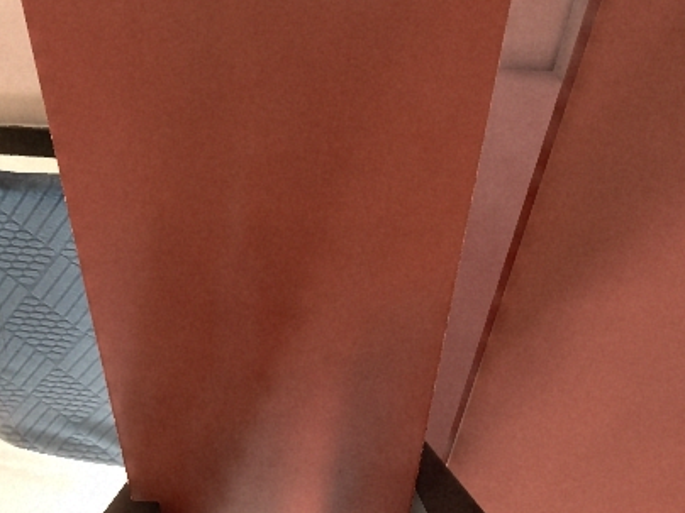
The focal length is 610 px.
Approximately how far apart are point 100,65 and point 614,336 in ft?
0.233

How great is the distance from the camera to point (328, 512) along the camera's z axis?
7.2cm

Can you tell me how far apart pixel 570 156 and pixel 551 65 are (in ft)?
1.140

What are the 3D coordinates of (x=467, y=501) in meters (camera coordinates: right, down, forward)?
(0.014, 0.028, 0.069)

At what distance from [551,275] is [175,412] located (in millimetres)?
47

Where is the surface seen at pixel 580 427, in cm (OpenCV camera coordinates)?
(3.6, 2.6, 9.6)

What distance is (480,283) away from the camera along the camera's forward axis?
231 mm

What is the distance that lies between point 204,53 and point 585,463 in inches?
3.59

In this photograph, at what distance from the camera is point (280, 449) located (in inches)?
2.57

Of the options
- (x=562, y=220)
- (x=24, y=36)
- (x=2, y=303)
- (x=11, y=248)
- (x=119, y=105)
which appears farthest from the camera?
(x=2, y=303)

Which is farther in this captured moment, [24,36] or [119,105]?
[24,36]

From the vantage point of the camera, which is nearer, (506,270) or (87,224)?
(87,224)

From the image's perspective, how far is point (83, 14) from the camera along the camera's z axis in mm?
41

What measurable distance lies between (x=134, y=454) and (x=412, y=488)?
0.032 meters

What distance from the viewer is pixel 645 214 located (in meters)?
0.072

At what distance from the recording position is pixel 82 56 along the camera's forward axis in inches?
1.68

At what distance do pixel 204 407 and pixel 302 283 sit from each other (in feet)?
0.061

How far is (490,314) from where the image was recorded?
3.25 inches

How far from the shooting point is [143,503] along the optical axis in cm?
6.9

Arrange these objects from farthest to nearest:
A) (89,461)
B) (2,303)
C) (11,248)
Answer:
(89,461)
(2,303)
(11,248)

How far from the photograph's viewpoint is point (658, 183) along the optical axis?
69 millimetres

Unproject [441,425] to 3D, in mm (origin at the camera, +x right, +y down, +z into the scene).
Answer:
(29, 50, 182)

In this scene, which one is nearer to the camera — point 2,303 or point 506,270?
point 506,270
